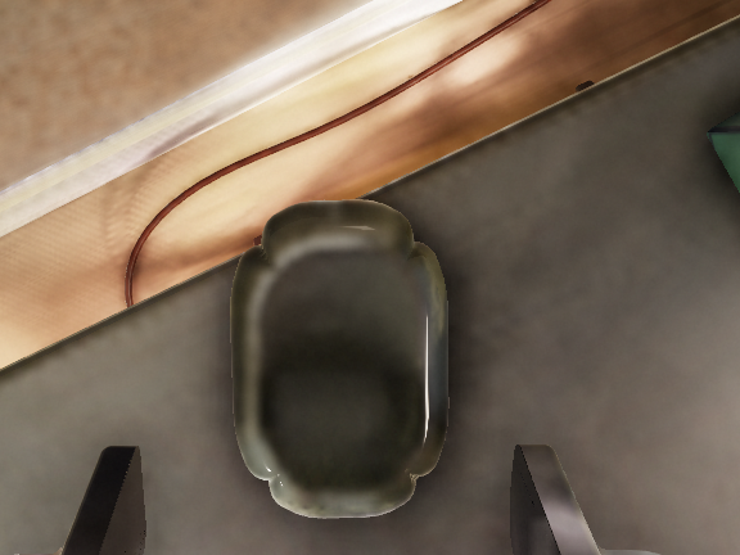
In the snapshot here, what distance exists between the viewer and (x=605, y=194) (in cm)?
20.4

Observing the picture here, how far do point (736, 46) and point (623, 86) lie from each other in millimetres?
26

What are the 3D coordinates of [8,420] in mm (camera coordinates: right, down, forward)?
(-83, 33, 203)

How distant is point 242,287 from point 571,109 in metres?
0.083

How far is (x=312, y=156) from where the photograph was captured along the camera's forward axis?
0.853 m

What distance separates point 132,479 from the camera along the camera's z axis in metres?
0.154

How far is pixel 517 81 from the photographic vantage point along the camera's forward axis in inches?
33.68

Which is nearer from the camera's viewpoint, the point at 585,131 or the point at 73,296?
the point at 585,131

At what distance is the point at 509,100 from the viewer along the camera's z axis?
85.7 centimetres

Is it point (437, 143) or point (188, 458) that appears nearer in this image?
point (188, 458)

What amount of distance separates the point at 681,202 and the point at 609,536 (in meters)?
0.079

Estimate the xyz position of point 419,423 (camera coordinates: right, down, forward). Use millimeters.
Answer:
(10, 30, 186)

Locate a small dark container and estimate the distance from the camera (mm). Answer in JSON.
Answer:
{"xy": [344, 398], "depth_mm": 185}

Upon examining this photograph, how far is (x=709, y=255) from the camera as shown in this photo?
0.207 m

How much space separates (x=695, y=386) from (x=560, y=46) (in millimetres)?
695

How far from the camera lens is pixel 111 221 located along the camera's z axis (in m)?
0.850

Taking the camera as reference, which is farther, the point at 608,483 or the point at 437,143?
the point at 437,143

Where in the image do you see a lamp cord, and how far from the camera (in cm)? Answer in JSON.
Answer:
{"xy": [226, 168], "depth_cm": 84.3}

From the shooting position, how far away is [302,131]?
0.850 metres
